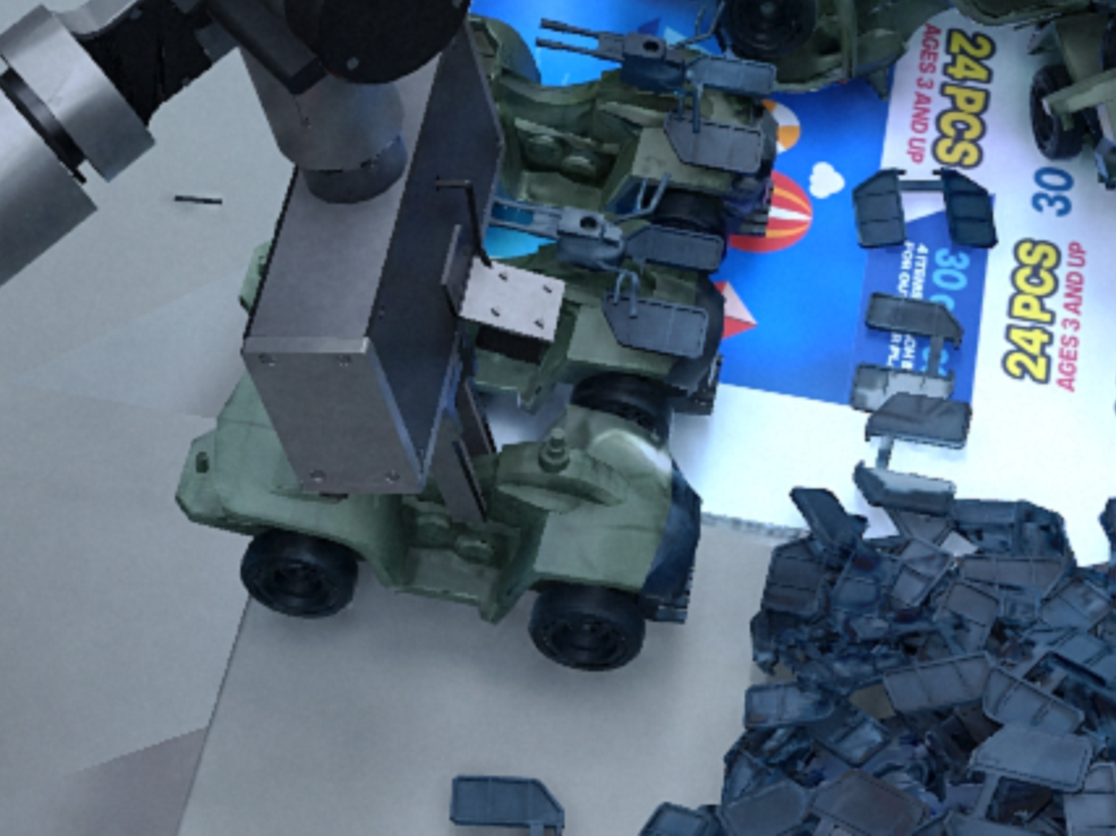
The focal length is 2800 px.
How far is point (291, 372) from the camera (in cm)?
89.6
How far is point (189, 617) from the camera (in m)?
1.925
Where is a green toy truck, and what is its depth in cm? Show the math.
Pixel: (615, 552)
Endpoints: (185, 464), (694, 559)
Apparent size = √((694 − 185)² + (559 − 464)²) = 518 px
Physical size ≈ 20.1 cm
Depth = focal length × physical size / apparent size = 2800 × 20.1 / 518 = 108.6 cm
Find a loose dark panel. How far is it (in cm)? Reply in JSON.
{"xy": [963, 197], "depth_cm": 128.4}
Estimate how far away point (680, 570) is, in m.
1.068
